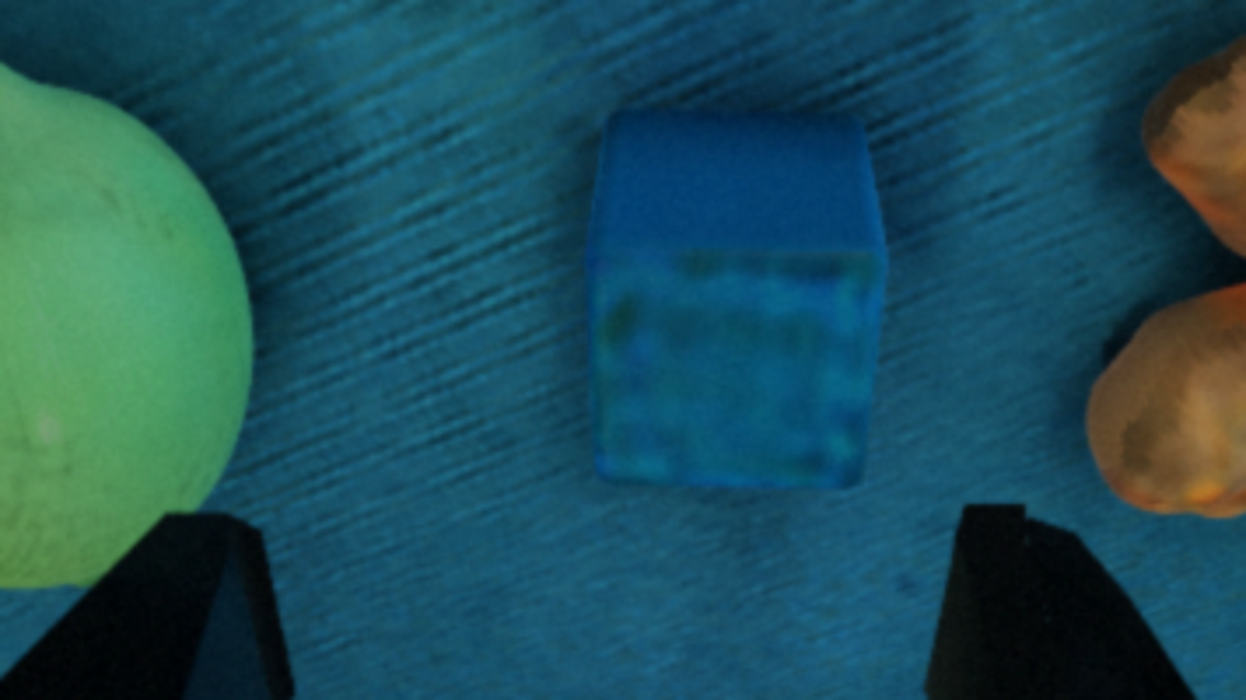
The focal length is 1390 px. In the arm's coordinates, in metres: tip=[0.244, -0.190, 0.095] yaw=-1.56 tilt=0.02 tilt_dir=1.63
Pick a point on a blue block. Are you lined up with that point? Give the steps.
Blue block: pixel (782, 369)
Where the gripper would land: (622, 393)
Offset right in the image ≈ 0.015 m
Offset up in the image ≈ 0.004 m
Image right, in the arm's axes = (cos(yaw), sin(yaw)) = (cos(-1.56), sin(-1.56)) = (0.011, -1.000)
Image up, in the arm's axes = (-sin(yaw), cos(yaw)) = (1.000, 0.011)
Move = offset right * image right + offset up * image up = 0.015 * (0.011, -1.000) + 0.004 * (1.000, 0.011) = (0.004, -0.015) m
Goal = tip + move = (0.244, -0.190) + (0.004, -0.015) = (0.248, -0.205) m
Length of the move = sqrt(0.004^2 + (-0.015)^2) = 0.016 m
Lined up (within 0.02 m)? 0.016 < 0.02, so yes
